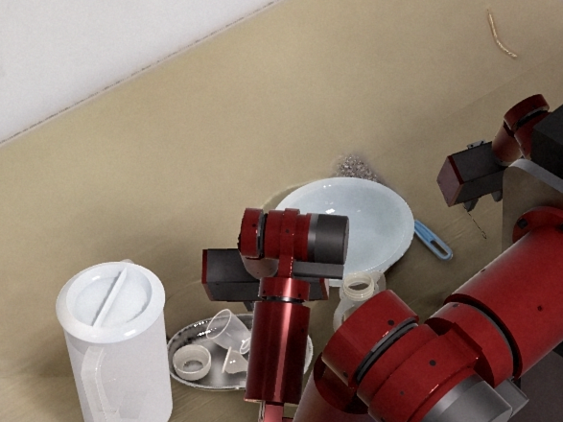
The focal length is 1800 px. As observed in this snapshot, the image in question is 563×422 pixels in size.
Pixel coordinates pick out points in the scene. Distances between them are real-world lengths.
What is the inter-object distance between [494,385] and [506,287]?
9.7cm

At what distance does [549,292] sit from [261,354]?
37.6 cm

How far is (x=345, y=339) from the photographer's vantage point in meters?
1.733

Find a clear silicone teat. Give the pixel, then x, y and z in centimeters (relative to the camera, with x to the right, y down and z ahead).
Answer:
(232, 359), at (-6.5, 19.6, 238.9)

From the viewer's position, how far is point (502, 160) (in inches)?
92.85

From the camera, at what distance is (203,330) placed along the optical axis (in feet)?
8.079

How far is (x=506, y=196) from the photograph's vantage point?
73.79 inches

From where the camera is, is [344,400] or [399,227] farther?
[399,227]

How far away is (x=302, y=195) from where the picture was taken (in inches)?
101.05

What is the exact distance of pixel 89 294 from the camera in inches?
88.49

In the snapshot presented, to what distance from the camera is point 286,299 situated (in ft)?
6.634

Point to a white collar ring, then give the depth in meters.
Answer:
(180, 358), 2.427 meters

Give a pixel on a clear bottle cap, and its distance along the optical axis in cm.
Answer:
(219, 327), 241.6 cm

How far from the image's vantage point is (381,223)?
2567 mm

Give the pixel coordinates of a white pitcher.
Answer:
(114,413)

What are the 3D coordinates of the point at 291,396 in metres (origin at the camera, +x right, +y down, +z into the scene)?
(0.011, 0.206, 1.998)

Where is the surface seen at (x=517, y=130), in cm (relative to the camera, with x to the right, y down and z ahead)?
(29.4, -10.0, 223.9)

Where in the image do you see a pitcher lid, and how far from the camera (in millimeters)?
(96, 296), 2244 millimeters

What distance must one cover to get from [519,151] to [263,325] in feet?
1.627

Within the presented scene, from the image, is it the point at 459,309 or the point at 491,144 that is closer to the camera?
the point at 459,309

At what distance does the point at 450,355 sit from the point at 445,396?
0.044 metres

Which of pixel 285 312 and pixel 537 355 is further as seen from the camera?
pixel 285 312

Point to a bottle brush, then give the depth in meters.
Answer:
(429,235), 2.554 meters
